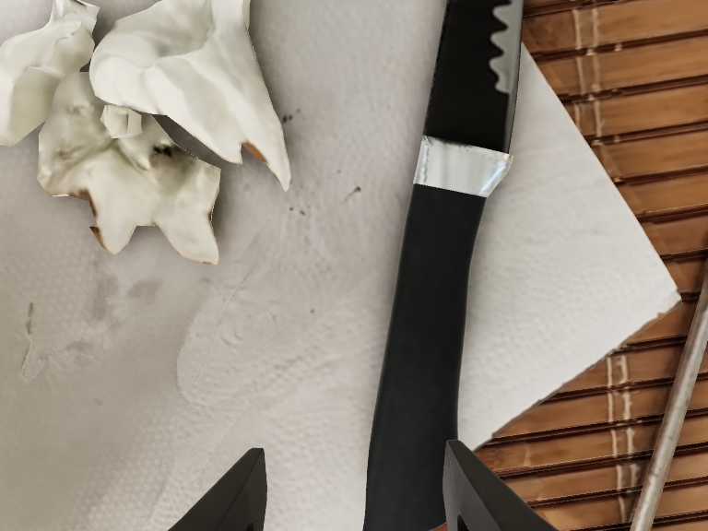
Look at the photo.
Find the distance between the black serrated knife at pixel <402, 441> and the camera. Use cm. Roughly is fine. Approximately 13 centimeters
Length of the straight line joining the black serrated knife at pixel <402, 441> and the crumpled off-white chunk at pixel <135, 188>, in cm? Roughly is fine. Approximately 10 centimeters
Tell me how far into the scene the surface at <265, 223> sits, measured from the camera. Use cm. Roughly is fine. Approximately 13 centimeters
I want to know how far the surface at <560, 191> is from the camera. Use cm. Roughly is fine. Approximately 13 centimeters
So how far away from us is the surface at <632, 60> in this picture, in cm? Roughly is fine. Approximately 13 centimeters
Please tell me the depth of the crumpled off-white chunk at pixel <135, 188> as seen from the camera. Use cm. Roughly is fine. Approximately 12 centimeters
